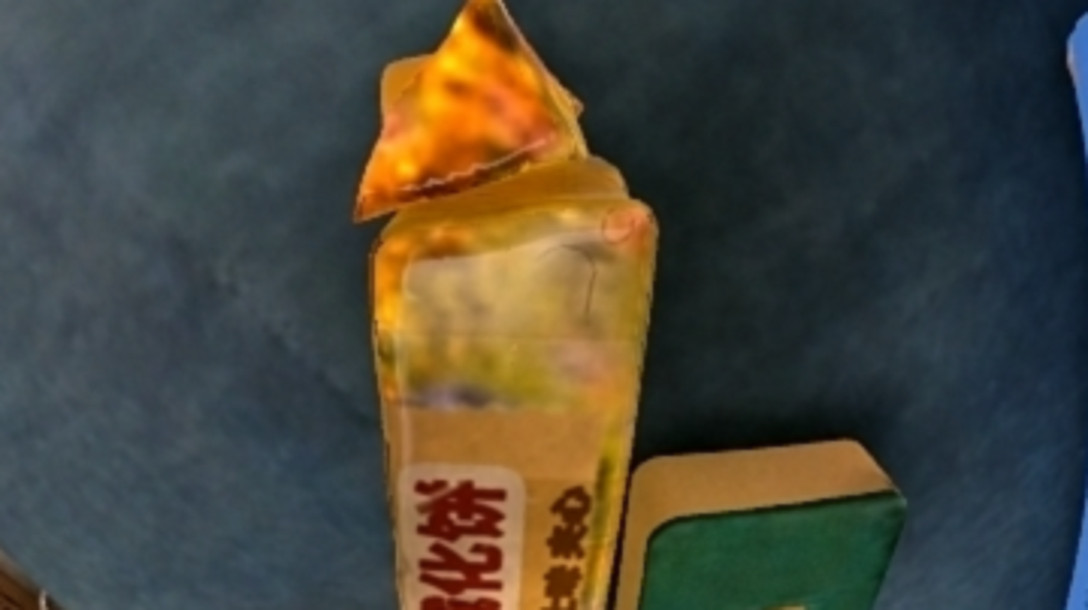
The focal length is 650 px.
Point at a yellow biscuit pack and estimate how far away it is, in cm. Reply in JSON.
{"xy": [545, 224], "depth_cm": 8.1}
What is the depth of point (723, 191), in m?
0.140
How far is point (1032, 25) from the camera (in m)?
0.125
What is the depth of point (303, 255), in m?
0.144
